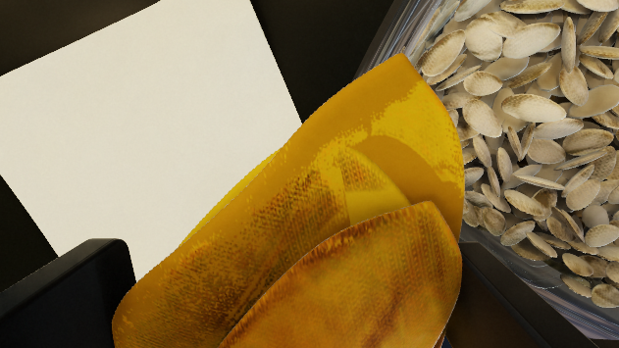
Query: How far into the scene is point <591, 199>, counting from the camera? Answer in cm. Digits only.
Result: 12.6
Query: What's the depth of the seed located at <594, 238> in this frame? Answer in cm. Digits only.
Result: 12.8
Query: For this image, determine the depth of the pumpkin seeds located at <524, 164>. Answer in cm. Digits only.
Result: 14.0
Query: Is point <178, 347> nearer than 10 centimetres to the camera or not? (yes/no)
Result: yes
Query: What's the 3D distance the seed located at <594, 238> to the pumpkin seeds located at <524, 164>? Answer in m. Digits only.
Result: 0.040
